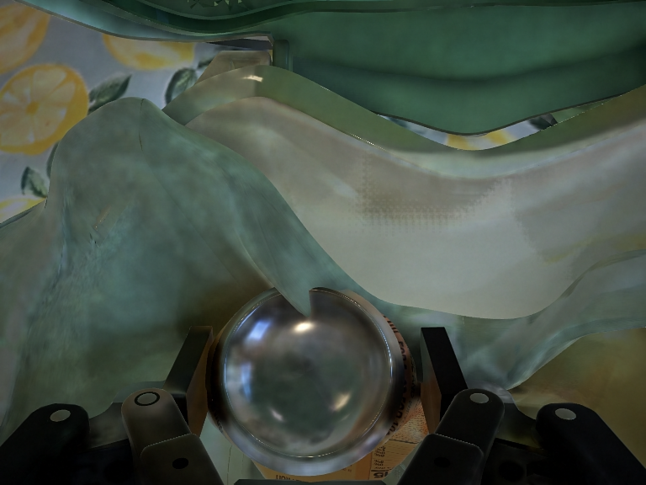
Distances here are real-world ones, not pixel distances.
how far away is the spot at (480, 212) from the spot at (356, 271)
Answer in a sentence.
I'd say 4.0 inches.
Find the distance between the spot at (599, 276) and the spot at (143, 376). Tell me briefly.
Looks like 5.7 inches.
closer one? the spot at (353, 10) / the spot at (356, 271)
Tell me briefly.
The spot at (353, 10), I think.
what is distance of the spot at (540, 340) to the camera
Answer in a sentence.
It's 7.0 inches away.
